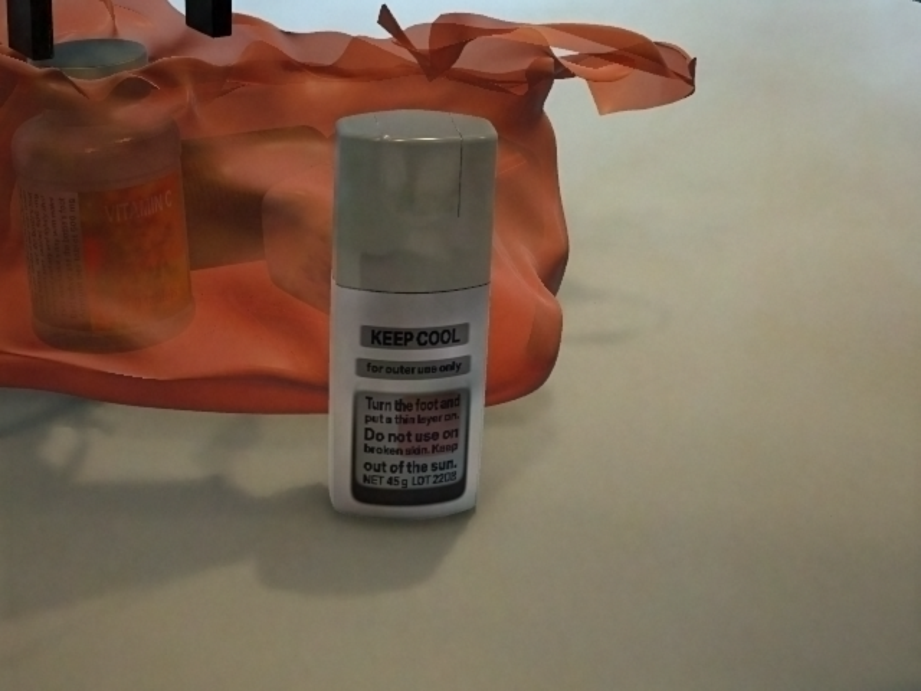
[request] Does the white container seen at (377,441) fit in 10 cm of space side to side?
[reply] yes
